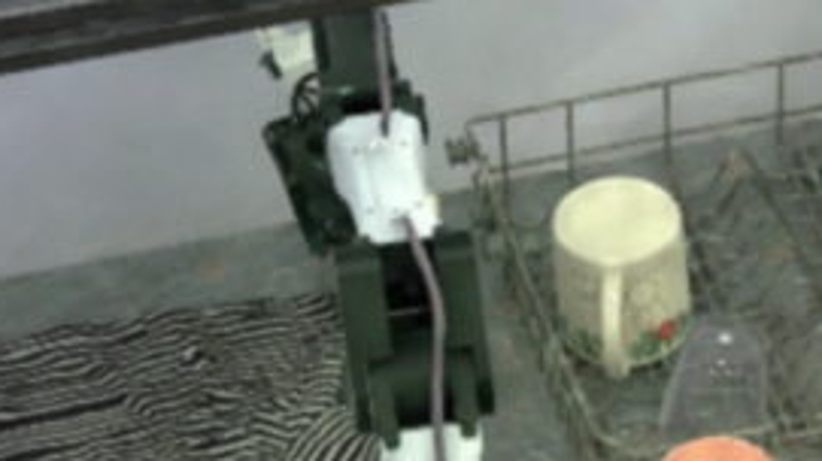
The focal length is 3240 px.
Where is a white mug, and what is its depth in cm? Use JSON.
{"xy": [620, 268], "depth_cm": 251.5}
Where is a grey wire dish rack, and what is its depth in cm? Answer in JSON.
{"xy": [808, 444], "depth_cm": 247.9}
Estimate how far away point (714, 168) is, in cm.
279.7
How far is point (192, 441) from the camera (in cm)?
250.2
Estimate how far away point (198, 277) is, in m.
2.675
